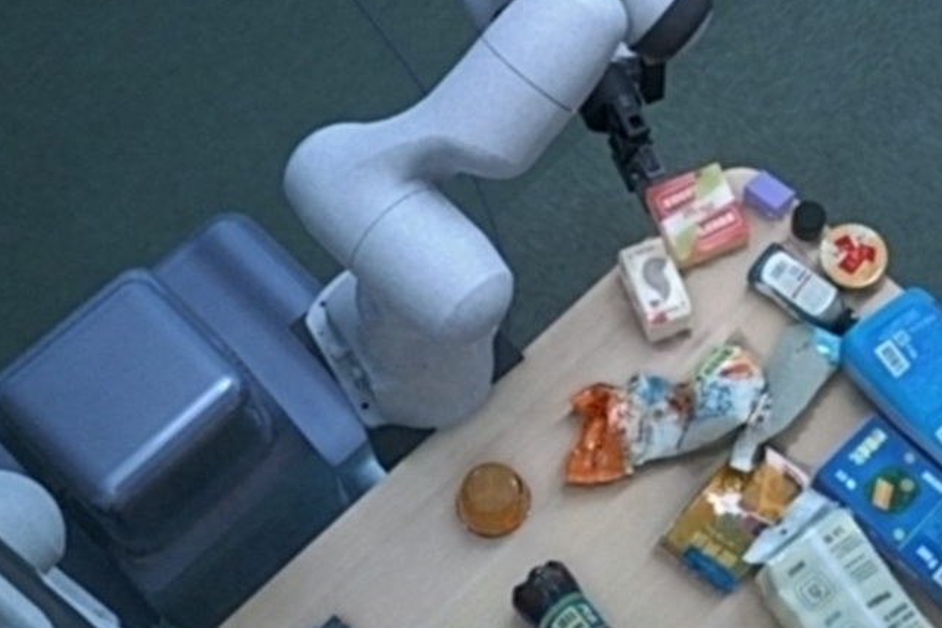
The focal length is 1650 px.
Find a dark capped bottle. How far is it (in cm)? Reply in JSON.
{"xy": [794, 280], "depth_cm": 186.3}
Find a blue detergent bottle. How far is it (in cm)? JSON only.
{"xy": [881, 352], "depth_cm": 178.9}
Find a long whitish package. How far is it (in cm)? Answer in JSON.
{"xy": [826, 572], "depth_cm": 167.1}
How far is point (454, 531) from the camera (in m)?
1.745
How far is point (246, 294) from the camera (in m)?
2.238
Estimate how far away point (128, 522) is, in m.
1.764
